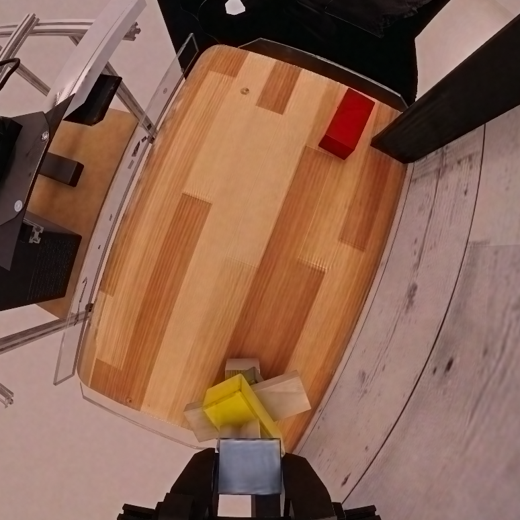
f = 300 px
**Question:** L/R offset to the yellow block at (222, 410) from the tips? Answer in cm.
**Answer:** Something like 1.7 cm left.

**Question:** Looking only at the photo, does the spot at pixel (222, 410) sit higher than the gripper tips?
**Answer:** Yes.

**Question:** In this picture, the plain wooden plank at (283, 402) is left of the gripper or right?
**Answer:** right

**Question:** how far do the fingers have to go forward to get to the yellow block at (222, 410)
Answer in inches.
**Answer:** The yellow block at (222, 410) is 1.8 in ahead.

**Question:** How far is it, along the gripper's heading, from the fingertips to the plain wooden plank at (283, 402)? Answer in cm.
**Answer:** 7.5 cm.

